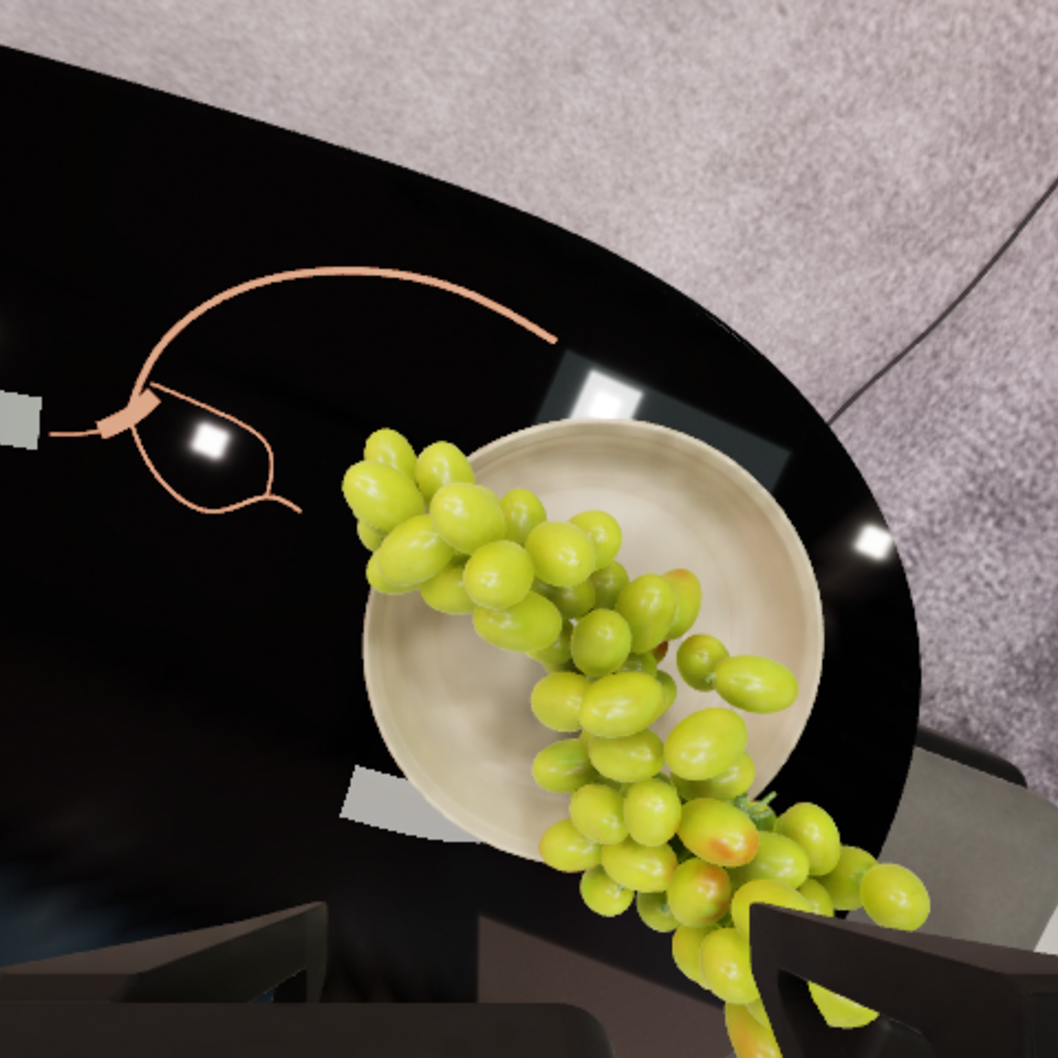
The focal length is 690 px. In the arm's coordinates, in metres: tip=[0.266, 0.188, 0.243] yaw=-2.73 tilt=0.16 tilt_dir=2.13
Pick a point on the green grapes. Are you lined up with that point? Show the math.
Green grapes: at (657, 825)
Where the gripper would land: (509, 660)
Offset right in the image ≈ 0.047 m
Offset up in the image ≈ -0.026 m
Image right, in the arm's axes = (cos(yaw), sin(yaw)) = (cos(-2.73), sin(-2.73)) = (-0.916, -0.400)
Image up, in the arm's axes = (-sin(yaw), cos(yaw)) = (0.400, -0.916)
Move = offset right × image right + offset up × image up = 0.047 × (-0.916, -0.400) + (-0.026) × (0.400, -0.916) = (-0.053, 0.005) m
New position = tip + move = (0.266, 0.188) + (-0.053, 0.005) = (0.213, 0.193) m
Length of the move = √((-0.053)² + 0.005²) = 0.053 m
Lined up (within 0.02 m)? 0.053 ≥ 0.02, so no
